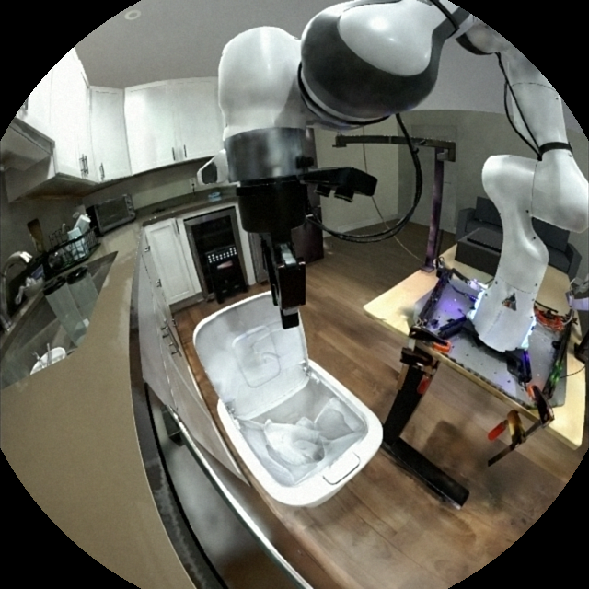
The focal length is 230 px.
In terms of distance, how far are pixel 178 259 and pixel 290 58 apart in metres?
1.974

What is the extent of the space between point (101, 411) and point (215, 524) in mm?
180

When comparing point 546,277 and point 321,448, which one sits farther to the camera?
point 546,277

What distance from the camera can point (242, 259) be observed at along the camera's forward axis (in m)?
2.211

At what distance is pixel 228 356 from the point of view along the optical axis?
0.503 metres

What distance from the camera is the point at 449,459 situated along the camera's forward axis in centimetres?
69.6

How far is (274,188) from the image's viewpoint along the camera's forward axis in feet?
0.648

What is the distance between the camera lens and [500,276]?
1.079ft

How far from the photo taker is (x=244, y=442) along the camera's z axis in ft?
1.496

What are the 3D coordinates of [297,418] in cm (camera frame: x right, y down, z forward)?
(1.3, 49.1, 81.8)

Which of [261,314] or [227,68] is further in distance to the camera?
[261,314]

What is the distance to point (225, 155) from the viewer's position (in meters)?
0.190

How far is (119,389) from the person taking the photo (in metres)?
0.182

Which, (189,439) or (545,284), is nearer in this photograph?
(189,439)

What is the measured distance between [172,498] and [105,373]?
169 mm

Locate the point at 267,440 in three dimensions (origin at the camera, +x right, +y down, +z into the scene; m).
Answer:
(-0.081, 0.437, 0.587)

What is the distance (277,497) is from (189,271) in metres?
1.935
